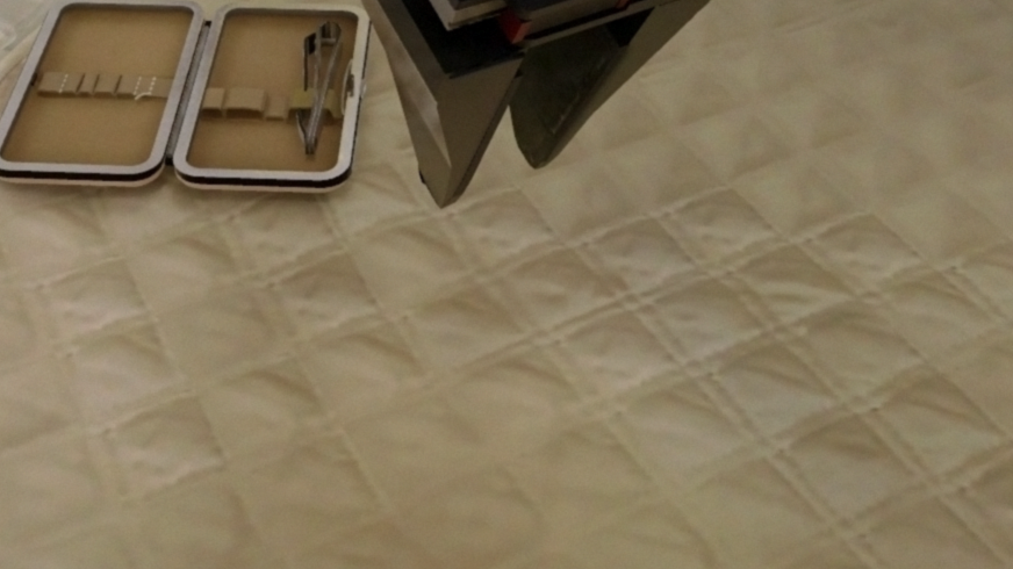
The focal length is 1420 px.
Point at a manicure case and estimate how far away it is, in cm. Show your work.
Location: (228, 77)
Edge pixels: (12, 88), (363, 99)
Apparent size = sqrt((363 - 12)**2 + (99 - 88)**2) = 351 px
Actual size ~ 12.5 cm
Depth = focal length * actual size / apparent size = 1420 * 12.5 / 351 = 50.6 cm
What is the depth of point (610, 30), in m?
0.343
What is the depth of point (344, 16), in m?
0.547
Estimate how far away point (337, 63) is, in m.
0.522
